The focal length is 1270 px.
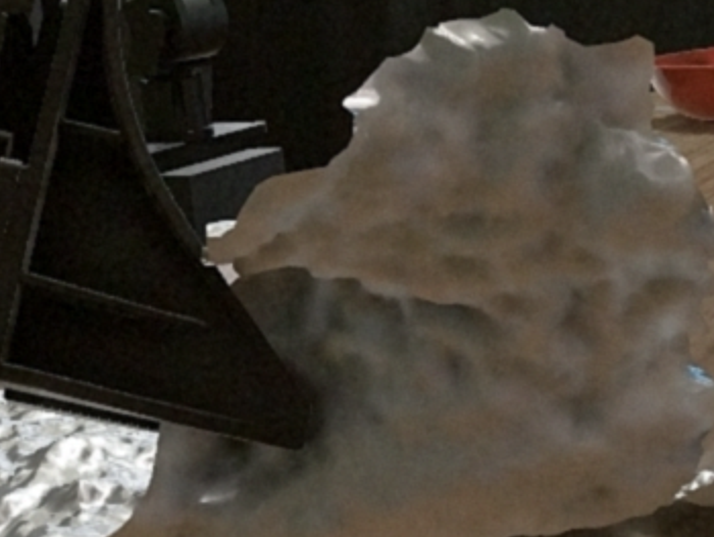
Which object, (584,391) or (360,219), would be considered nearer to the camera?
(360,219)

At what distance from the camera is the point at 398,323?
0.314m

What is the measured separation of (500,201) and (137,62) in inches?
36.89

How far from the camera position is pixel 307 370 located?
1.065 ft

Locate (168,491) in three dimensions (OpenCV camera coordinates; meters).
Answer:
(-0.048, 0.057, 0.318)

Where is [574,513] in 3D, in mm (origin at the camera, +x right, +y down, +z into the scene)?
(54, 62, 325)

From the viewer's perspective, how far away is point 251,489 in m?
0.321

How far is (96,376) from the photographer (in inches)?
11.65

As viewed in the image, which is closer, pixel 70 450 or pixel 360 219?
pixel 360 219

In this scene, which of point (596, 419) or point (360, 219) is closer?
point (360, 219)

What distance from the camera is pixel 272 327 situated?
33.1cm

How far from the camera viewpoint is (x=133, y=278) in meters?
0.302

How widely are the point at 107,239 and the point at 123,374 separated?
33 millimetres

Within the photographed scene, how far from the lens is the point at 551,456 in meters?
0.312

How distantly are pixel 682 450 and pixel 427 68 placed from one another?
0.418 ft

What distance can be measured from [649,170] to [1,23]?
0.150m

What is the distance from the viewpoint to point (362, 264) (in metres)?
0.291
